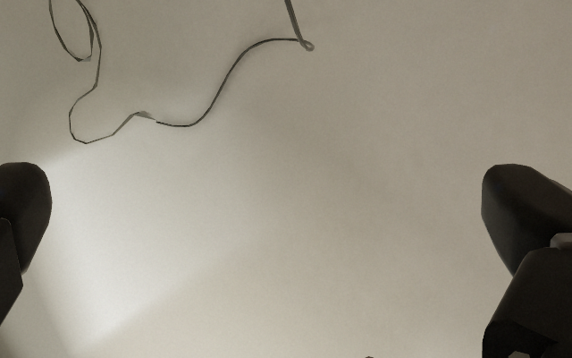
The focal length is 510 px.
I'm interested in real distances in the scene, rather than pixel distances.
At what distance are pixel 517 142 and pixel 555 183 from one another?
0.49 m

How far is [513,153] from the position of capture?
0.56 meters

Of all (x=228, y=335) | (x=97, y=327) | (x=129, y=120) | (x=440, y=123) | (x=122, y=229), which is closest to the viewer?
(x=440, y=123)

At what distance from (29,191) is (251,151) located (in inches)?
29.79

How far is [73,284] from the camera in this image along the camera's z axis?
186.4cm

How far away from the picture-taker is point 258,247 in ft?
3.19

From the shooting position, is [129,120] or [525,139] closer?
[525,139]

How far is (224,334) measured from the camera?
123.0 centimetres

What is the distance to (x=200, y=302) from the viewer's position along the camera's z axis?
1.24 meters

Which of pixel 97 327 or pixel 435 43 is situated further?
pixel 97 327

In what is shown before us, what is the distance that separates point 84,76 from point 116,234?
464mm

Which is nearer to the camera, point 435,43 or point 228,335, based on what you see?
point 435,43

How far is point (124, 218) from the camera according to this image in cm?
131.8

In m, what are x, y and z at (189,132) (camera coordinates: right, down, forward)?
(-0.180, -0.088, 0.954)

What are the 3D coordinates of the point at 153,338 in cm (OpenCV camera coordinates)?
(-40.8, 49.1, 156.8)

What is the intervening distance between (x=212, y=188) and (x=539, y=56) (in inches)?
25.17

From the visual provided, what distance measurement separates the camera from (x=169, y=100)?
95.4 centimetres

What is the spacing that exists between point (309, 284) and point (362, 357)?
0.524 feet

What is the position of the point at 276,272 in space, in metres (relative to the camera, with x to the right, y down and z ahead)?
(-0.018, 0.178, 0.970)

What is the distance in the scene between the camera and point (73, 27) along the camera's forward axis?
1.06 metres

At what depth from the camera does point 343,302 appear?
2.875 feet

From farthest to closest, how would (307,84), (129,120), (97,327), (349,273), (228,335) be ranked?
(97,327) > (228,335) > (129,120) > (349,273) > (307,84)

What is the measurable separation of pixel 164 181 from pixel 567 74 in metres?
0.81
